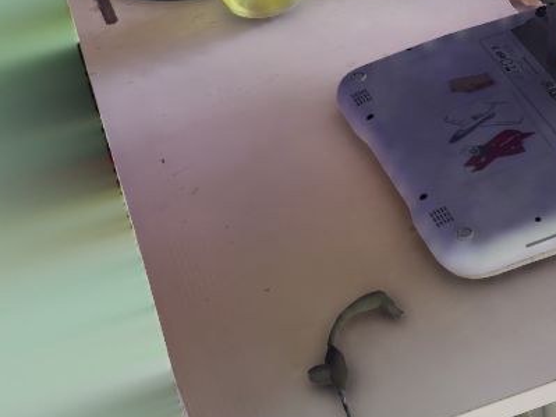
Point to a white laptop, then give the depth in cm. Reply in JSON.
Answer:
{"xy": [471, 122], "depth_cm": 107.0}

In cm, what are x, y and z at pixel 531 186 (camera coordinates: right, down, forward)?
(17.4, -1.5, 99.9)

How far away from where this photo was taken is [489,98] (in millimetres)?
1087

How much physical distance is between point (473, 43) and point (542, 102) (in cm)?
10.2

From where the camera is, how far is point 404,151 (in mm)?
1062

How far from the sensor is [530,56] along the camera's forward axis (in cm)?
112.0

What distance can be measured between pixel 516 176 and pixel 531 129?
2.12 inches

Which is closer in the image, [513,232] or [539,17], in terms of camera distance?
[513,232]

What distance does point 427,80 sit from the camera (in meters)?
1.123

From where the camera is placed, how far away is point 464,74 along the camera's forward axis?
1118 mm

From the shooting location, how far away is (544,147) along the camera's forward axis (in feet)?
3.375

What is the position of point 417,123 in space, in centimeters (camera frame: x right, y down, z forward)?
(10.3, -6.3, 108.4)

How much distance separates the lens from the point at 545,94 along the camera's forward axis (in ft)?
3.537

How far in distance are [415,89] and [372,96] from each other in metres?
0.034

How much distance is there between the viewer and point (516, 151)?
1032 millimetres

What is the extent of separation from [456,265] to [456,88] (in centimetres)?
18.6
